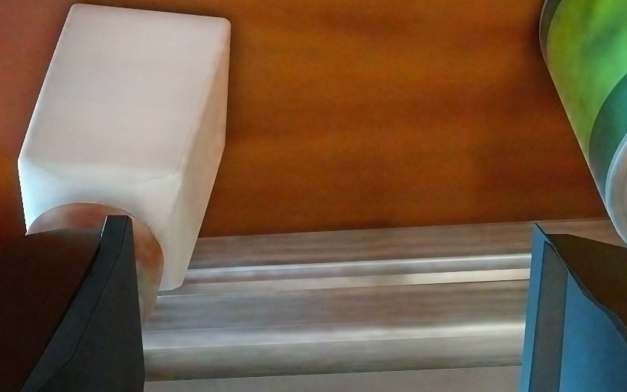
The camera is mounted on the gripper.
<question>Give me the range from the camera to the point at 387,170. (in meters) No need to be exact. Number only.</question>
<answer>0.21</answer>
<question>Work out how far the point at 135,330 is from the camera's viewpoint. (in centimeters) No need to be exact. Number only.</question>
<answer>10</answer>
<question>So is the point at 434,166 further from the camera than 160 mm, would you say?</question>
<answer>Yes.</answer>
